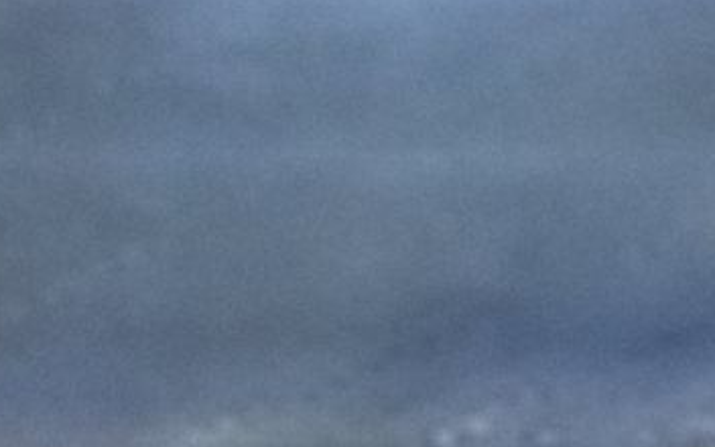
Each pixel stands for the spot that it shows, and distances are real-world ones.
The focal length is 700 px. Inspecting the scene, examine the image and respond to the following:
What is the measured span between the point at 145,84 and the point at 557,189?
4.2 cm

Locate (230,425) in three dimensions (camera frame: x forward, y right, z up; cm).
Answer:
(7.8, -1.2, -2.1)

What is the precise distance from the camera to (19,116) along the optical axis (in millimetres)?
79

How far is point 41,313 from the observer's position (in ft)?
0.267

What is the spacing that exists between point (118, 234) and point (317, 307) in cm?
2.1

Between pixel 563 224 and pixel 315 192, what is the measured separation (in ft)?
0.083

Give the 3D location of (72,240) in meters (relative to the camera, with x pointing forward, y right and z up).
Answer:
(0.080, -0.028, -0.002)

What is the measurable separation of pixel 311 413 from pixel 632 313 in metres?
0.035

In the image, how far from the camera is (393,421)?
7.4 cm

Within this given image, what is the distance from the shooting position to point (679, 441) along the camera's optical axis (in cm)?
6.8

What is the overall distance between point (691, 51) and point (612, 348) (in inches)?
1.22

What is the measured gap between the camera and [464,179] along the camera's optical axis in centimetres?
7.0

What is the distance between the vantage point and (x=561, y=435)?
0.070 metres

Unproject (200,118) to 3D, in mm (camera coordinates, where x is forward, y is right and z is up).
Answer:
(75, -15, 10)

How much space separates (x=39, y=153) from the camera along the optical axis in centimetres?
7.9

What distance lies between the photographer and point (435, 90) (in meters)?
0.069

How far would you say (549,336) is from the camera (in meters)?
0.070
